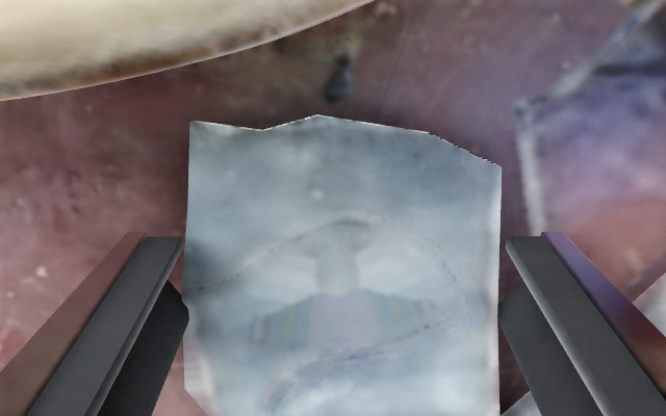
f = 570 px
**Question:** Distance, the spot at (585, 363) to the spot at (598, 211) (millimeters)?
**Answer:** approx 63 millimeters

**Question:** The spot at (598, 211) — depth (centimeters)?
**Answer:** About 13.6 centimeters from the camera.

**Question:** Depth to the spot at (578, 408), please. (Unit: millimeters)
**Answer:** 92 millimeters from the camera.

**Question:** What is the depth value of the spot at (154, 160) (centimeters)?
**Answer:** Estimated at 13.1 centimeters.

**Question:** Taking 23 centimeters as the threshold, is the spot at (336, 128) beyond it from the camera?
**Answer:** no

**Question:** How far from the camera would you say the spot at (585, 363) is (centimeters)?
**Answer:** The spot at (585, 363) sits about 8.3 centimeters away.

